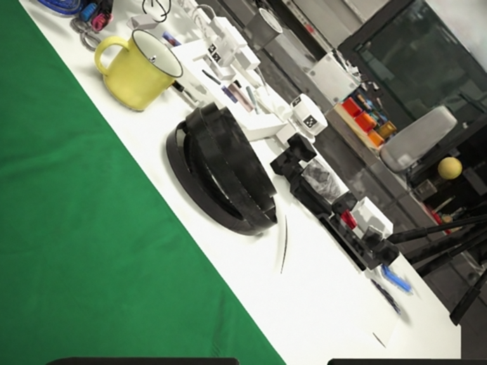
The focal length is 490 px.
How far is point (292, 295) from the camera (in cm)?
76.4
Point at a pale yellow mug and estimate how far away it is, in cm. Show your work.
Position in the image: (141, 81)
Edge pixels: (109, 36), (161, 93)
Span in pixels = sqrt((161 - 109)**2 + (93 - 36)**2) = 77 px
Physical span ~ 11.0 cm
Distance = focal length * physical span / span in pixels = 490 * 11.0 / 77 = 70.0 cm
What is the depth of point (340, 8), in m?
1.894
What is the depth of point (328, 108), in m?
1.650
